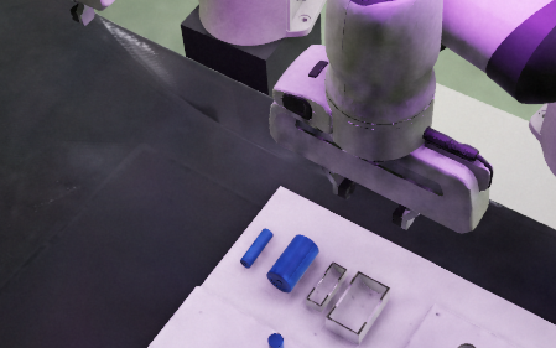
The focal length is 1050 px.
1. Which one is closer up, the spot at pixel (150, 48) or the spot at pixel (520, 147)?
the spot at pixel (150, 48)
2. Depth to the spot at pixel (36, 193), please. Answer in m.
1.27m
3. What's the length of the vector from the spot at pixel (150, 48) to the spot at pixel (244, 190) (m)?
0.27m
4. What's the distance between the spot at pixel (197, 143) and the spot at pixel (164, 104) (m)?
0.08m
